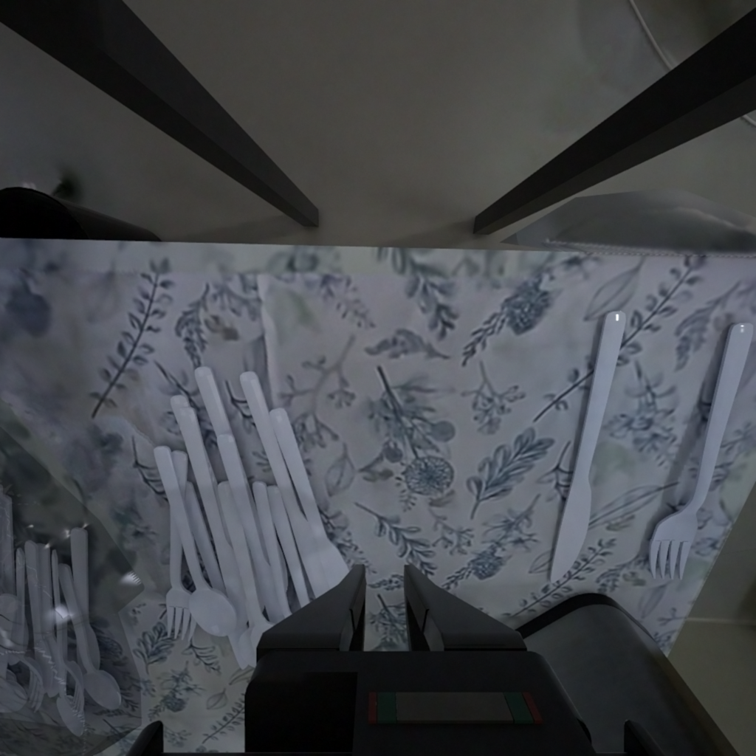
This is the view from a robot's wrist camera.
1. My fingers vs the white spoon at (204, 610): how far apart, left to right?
129 mm to the left or so.
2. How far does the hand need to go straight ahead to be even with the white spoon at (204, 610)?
Around 67 mm to go.
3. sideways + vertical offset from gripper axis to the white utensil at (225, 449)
To center the white utensil at (225, 449) on the tool axis, the gripper moves 91 mm to the left and 57 mm up.
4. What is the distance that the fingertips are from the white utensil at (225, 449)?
110 mm away.
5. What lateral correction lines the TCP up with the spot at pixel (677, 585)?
Roughly 202 mm to the right for the spot at pixel (677, 585).
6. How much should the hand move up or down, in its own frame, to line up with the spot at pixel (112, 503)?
The TCP, moving up or down in the end effector's frame to center on the spot at pixel (112, 503), needs to go 15 mm up.
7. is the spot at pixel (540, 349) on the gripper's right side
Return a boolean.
true
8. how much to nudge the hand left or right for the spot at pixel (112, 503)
Something like 179 mm to the left.
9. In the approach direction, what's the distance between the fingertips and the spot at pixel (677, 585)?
56 mm more.
